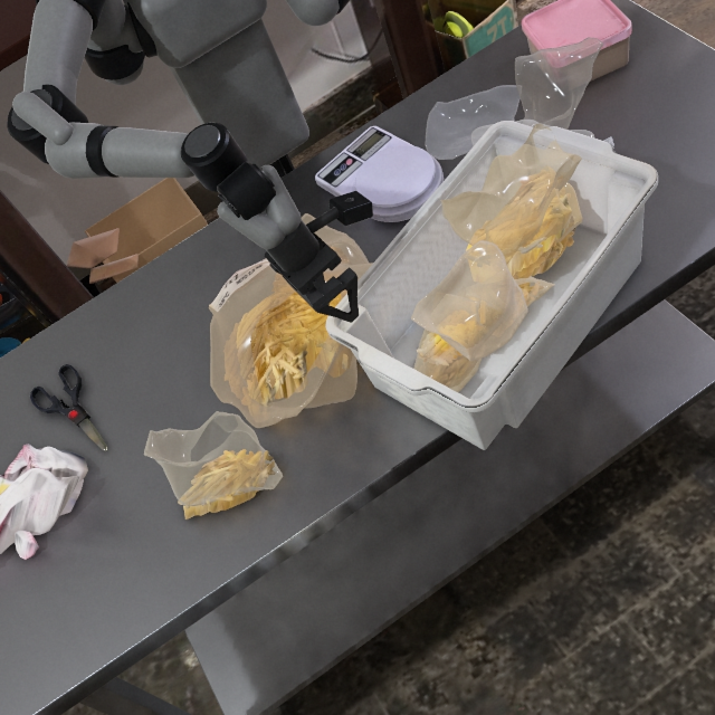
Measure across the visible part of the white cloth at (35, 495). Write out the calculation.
Actual size: about 16.2 cm
Edge pixels: (16, 551), (52, 448)
Size in pixels = sqrt((52 - 16)^2 + (551 - 448)^2) = 109 px
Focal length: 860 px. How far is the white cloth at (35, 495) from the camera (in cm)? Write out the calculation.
Depth = focal length * actual size / size in pixels = 860 * 16.2 / 109 = 127.8 cm
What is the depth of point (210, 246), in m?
1.562
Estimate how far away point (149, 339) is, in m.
1.478
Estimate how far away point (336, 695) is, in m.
1.913
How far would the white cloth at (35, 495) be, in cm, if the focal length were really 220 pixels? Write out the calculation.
Depth = focal length * actual size / size in pixels = 220 * 16.2 / 109 = 32.7 cm
